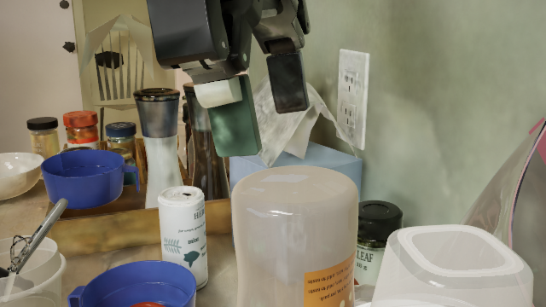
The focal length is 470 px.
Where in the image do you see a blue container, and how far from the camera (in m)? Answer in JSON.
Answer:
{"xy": [61, 177], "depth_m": 0.588}

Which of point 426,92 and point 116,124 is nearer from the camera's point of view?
point 426,92

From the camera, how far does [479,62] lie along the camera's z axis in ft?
1.207

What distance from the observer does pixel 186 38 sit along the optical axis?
18.1 centimetres

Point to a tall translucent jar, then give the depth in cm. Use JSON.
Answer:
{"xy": [316, 212], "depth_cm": 25.5}

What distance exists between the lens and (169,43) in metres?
0.183

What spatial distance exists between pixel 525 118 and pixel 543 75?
0.032 metres

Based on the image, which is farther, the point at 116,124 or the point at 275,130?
the point at 116,124

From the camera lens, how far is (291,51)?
29.2 centimetres

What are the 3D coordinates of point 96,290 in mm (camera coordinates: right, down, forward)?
(-172, 133, 460)

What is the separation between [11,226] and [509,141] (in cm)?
65.4

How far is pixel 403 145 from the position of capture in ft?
1.569

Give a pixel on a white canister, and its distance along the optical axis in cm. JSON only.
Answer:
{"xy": [188, 233], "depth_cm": 50.3}

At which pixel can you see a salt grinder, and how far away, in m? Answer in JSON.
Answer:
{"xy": [157, 129], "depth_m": 0.624}

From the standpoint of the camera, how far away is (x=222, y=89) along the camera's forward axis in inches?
7.80

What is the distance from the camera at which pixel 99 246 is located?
605mm

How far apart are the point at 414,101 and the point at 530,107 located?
0.134 m

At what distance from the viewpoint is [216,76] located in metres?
0.197

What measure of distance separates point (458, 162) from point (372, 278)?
5.11 inches

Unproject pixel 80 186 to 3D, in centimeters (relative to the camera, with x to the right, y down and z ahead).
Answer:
(-24.2, 4.1, 59.5)

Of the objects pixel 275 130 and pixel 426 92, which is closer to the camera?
pixel 426 92
